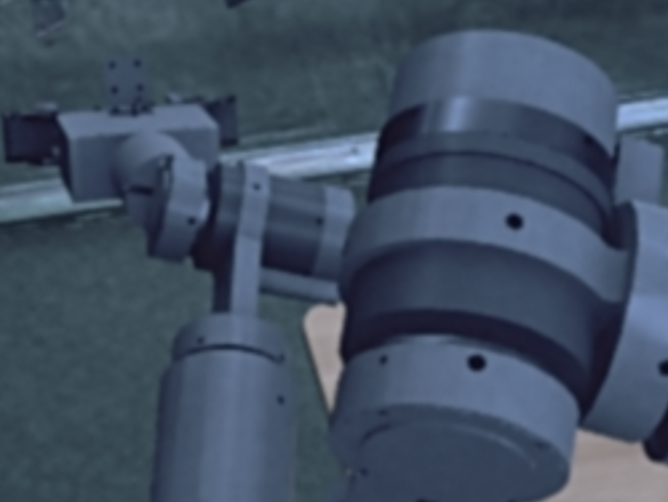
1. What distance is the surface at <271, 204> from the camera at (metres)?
1.34m.
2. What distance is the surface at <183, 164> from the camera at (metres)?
1.34m.
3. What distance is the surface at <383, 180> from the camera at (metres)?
0.90m.
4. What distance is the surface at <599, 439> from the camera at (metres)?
2.26m.
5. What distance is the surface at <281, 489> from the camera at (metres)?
1.24m.
